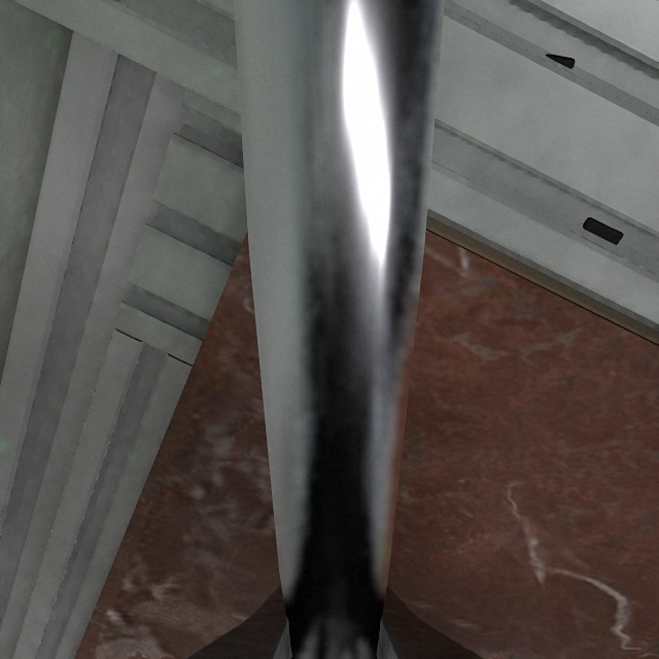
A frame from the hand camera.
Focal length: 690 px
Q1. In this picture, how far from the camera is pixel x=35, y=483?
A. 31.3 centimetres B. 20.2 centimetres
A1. A. 31.3 centimetres

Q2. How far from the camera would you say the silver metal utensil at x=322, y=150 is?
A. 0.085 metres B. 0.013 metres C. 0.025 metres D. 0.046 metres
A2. A. 0.085 metres

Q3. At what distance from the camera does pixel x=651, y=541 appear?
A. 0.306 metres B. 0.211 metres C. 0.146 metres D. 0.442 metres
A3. B. 0.211 metres

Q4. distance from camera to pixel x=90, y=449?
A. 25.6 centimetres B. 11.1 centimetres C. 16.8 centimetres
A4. A. 25.6 centimetres

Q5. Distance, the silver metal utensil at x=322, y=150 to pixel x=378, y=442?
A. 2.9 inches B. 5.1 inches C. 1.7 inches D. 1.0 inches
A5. C. 1.7 inches

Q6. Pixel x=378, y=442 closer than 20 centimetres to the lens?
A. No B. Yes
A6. B. Yes

